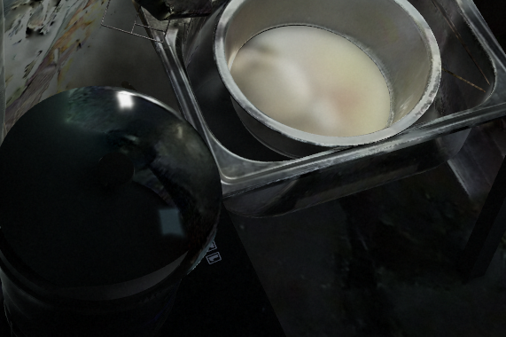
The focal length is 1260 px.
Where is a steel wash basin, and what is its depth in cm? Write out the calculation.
Pixel: (330, 50)
Edges: (220, 78), (433, 35)
Span in the image = √((433 - 220)² + (78 - 35)²) = 217 px
Actual span ≈ 36.4 cm
Depth = focal length × actual span / span in the image = 1260 × 36.4 / 217 = 211.4 cm
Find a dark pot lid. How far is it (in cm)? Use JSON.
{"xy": [118, 153], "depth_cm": 141.2}
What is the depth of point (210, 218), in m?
1.450
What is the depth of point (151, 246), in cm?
140.5
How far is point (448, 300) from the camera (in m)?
2.634
